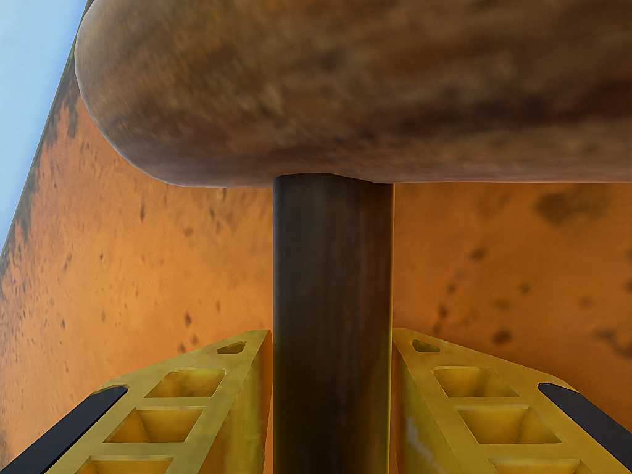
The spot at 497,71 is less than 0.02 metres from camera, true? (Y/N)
N.

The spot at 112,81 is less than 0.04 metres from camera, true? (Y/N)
N.

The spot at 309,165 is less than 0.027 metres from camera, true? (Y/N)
N.

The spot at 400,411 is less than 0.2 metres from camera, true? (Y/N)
Y.

